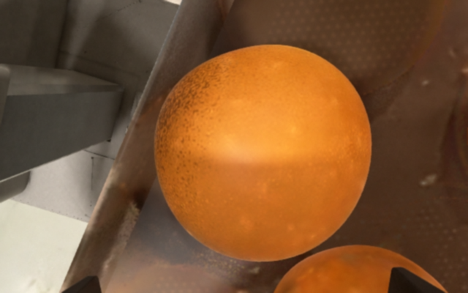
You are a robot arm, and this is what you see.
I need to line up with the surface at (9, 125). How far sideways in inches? Left by 10.2 inches
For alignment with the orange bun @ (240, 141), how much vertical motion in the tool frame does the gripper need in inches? Up by 1.1 inches
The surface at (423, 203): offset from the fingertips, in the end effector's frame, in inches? Right by 3.9 inches, down by 1.1 inches and forward by 3.8 inches
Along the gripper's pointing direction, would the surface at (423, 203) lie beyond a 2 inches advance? Yes
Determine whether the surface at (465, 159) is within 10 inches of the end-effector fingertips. Yes
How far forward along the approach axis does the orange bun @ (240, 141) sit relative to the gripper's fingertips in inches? About 1.7 inches
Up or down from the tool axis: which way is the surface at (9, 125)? Down
